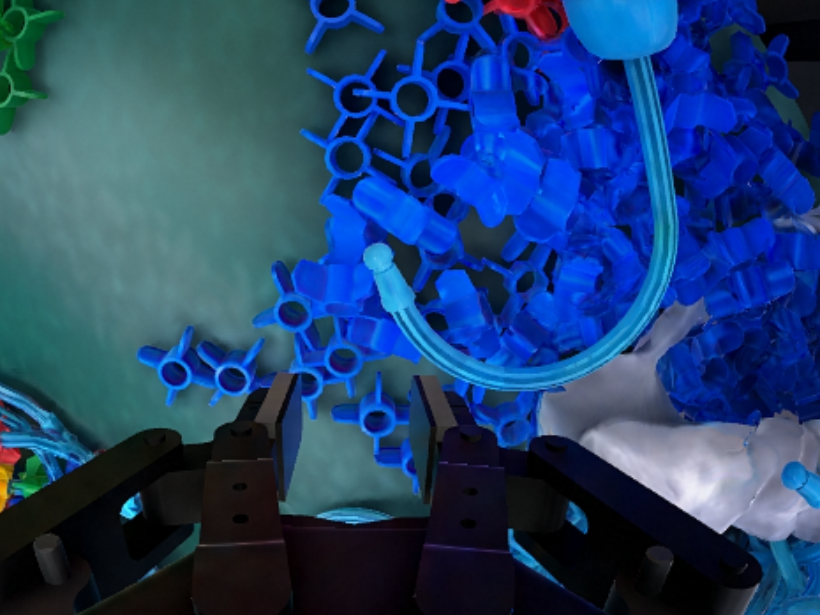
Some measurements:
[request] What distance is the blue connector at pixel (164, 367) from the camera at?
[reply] Around 0.308 metres.
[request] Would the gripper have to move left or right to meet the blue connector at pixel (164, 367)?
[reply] Easy: left.
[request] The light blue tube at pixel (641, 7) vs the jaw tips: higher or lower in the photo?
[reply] In the photo, the light blue tube at pixel (641, 7) appears higher than the jaw tips.
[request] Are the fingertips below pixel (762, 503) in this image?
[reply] No.
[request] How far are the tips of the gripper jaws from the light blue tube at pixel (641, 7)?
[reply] I estimate 0.173 metres.
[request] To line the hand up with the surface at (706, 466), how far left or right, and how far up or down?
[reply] Translate 0.170 metres right and 0.056 metres down.
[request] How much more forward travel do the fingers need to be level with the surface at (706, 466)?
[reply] Around 0.046 metres forward.
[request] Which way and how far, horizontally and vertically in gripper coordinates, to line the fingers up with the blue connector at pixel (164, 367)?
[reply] Move the gripper 0.118 metres left and 0.042 metres down.
